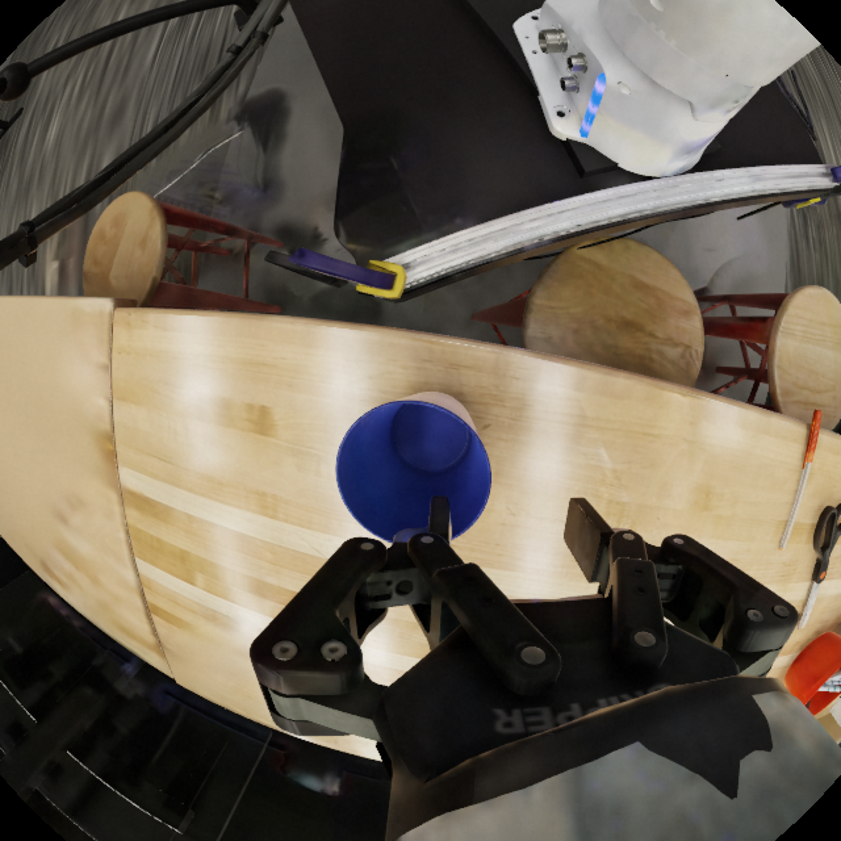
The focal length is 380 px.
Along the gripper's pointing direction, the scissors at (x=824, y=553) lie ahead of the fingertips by 0.065 metres.
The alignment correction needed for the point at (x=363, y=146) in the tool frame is 0.097 metres to the left and 0.256 metres up.
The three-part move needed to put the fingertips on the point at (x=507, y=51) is 0.034 metres to the right, 0.356 metres up and 0.137 metres forward.
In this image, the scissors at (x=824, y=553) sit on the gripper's right.
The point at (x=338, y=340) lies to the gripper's left.
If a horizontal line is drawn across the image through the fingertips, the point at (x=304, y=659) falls below it.
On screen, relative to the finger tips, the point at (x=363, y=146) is higher.
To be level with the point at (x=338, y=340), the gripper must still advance 0.126 metres.
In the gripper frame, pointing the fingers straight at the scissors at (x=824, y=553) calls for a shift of 0.415 metres to the right and 0.121 metres down.
